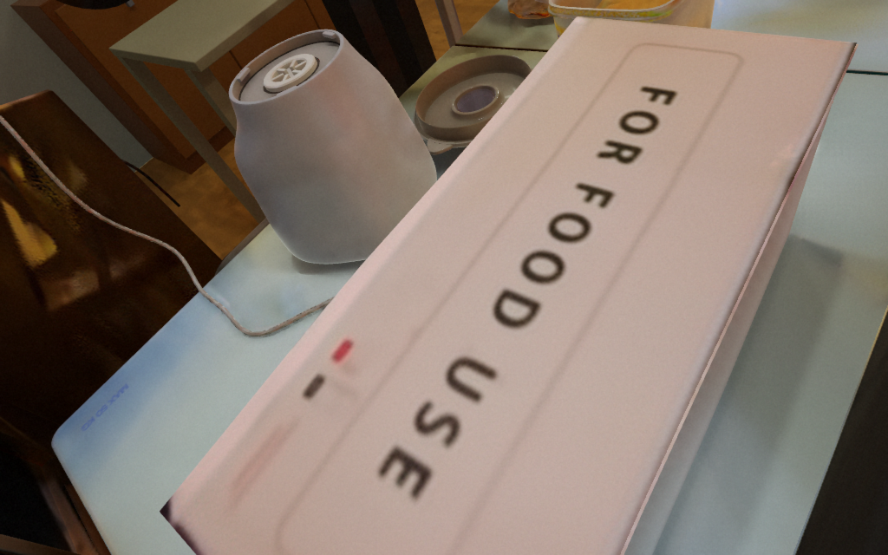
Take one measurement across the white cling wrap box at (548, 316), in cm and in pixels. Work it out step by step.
Actual size ≈ 17.3 cm
Edges: (413, 206), (701, 441)
Size in the image = sqrt((701 - 413)^2 + (441 - 206)^2) = 372 px
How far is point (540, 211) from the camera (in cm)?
22.8
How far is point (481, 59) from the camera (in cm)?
55.1
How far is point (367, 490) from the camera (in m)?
0.171
